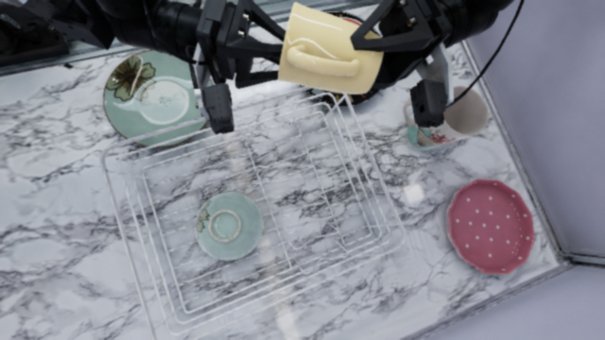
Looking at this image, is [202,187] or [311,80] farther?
[202,187]

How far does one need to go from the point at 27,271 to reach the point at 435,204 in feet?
2.517

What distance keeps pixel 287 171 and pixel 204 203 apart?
17.1cm

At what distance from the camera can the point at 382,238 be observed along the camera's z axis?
0.576 metres

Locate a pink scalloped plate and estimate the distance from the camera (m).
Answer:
[485, 235], 0.604 m

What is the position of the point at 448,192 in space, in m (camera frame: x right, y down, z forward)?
(0.318, 0.048, 0.617)

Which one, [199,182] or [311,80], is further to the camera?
[199,182]

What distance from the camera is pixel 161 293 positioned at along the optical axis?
0.502 metres

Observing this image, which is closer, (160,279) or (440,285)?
(160,279)

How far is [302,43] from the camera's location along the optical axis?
0.282 m

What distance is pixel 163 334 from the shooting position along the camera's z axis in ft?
1.609

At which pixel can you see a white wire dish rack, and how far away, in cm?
[141, 293], 39.4 cm

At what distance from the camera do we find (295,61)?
0.850ft

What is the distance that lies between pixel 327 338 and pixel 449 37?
1.717 ft

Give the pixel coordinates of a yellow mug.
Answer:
(302,60)

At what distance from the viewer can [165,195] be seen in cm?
53.3

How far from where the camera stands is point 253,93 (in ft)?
1.954

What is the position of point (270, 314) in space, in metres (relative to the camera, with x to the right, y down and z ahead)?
(-0.058, 0.267, 0.520)

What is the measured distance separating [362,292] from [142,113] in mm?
550

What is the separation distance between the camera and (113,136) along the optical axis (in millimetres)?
539
